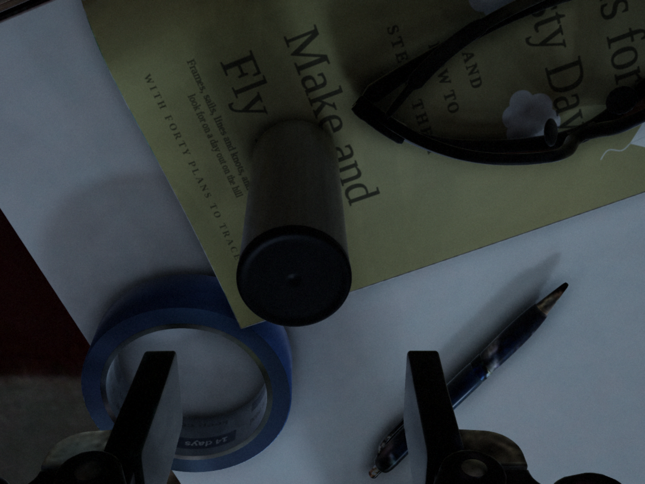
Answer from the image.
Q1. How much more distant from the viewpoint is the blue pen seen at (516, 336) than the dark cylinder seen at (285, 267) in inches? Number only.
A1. 5.6

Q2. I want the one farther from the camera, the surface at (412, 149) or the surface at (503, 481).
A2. surface at (412, 149)

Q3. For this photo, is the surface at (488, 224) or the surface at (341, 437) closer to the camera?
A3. surface at (488, 224)

